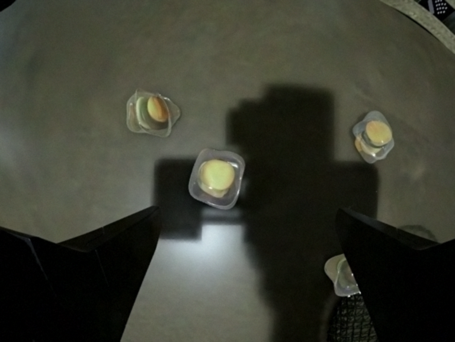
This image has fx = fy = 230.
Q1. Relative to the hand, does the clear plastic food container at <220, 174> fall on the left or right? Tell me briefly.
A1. Left.

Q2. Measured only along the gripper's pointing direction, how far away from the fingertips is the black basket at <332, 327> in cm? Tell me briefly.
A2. 2.4 cm more.

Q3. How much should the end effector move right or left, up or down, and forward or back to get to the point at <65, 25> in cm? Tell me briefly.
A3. 23.1 cm left, 17.4 cm up and 15.9 cm forward, relative to the hand.

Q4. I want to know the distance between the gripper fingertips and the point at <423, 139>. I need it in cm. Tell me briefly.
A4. 23.4 cm.

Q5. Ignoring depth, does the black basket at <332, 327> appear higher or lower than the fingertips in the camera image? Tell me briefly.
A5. The black basket at <332, 327> is lower in the camera image.

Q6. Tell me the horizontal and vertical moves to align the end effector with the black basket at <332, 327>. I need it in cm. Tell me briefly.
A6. 8.8 cm right and 13.9 cm down to line up with the black basket at <332, 327>.

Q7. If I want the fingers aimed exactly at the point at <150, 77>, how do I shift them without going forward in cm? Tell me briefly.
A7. Approximately 8.9 cm left and 7.8 cm up.

